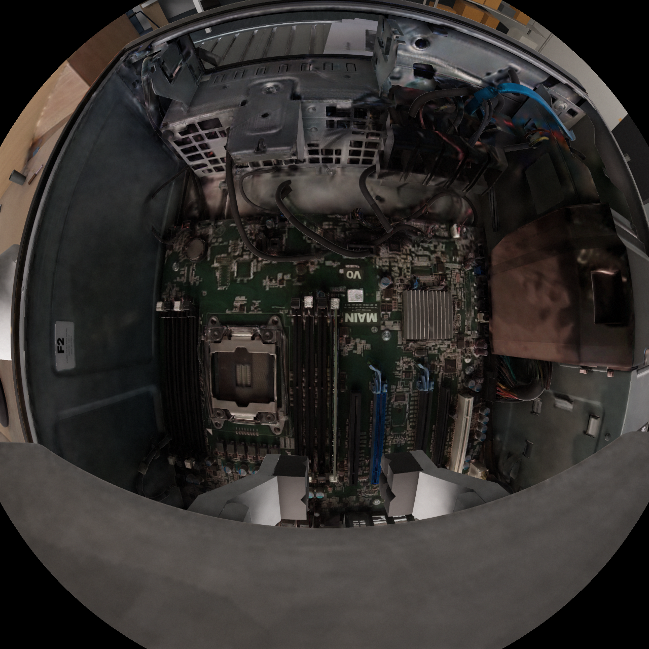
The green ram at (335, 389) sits 6.9 inches from the camera.
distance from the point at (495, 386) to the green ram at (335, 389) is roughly 5.7 inches
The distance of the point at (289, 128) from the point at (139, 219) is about 5.8 inches.
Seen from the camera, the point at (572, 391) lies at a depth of 4.4 inches.
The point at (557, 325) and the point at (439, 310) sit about 4.0 inches from each other.
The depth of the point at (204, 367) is 8.3 inches.
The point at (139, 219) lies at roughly 6.6 inches from the camera.
